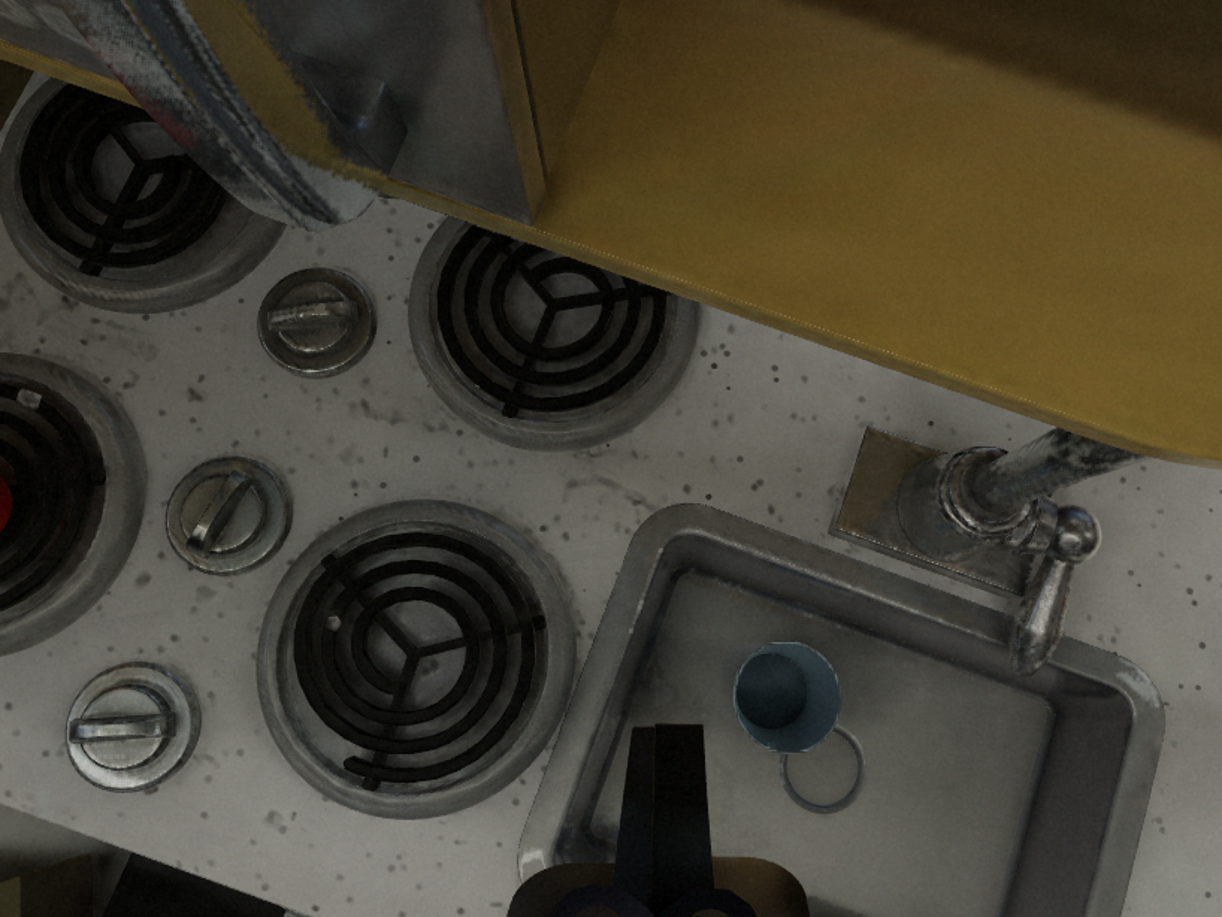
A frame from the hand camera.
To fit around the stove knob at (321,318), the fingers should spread 35 millimetres.
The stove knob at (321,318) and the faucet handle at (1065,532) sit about 334 millimetres from each other.
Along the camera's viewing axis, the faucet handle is 412 millimetres out.
